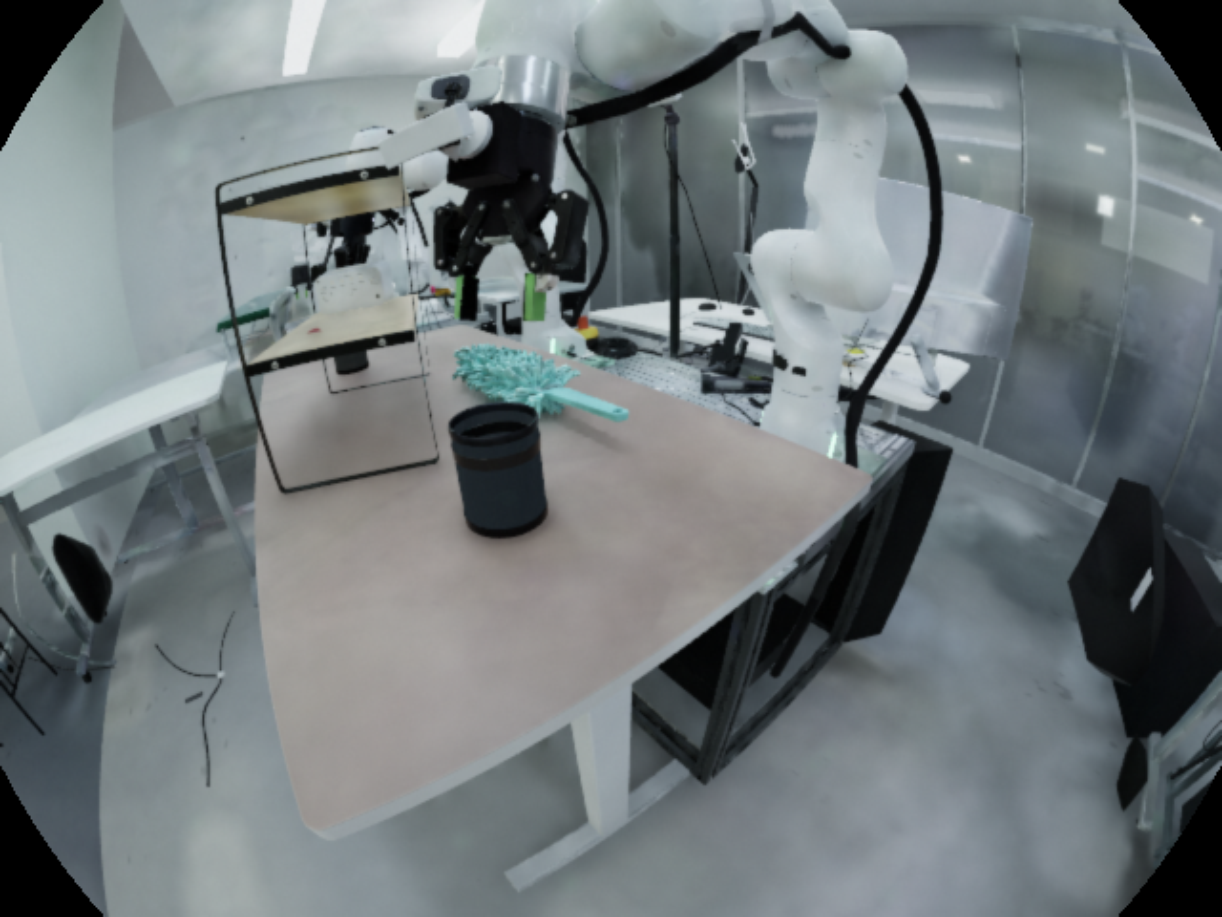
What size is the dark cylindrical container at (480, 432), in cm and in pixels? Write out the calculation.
Physical span ≈ 12.6 cm
Edge pixels: (490, 403), (507, 538)
Span in the image = √((507 - 490)² + (538 - 403)²) = 136 px
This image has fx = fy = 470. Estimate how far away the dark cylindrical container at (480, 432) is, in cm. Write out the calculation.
Depth = focal length × physical span / span in the image = 470 × 12.6 / 136 = 43.5 cm
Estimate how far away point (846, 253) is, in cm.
51.5
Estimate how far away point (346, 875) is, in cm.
63.3
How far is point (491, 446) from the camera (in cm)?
36.2
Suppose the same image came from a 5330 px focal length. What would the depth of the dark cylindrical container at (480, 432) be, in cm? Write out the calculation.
Depth = focal length × physical span / span in the image = 5330 × 12.6 / 136 = 493.8 cm
